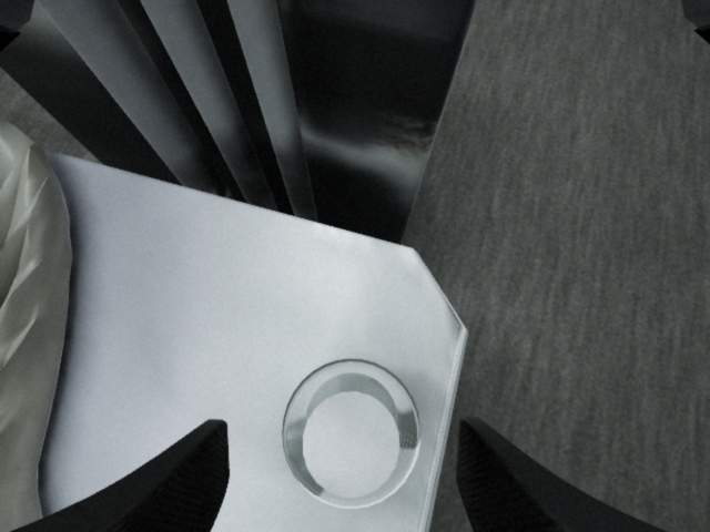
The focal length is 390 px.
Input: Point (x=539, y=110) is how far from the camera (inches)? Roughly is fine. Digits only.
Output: 41
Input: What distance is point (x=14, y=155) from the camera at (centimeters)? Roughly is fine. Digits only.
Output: 29
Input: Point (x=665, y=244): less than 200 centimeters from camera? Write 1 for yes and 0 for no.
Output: 1
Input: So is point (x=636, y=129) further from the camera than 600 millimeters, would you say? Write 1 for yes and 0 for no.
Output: 1
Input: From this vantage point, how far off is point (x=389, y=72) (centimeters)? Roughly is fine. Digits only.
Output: 28
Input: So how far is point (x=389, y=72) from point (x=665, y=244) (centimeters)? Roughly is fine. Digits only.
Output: 95
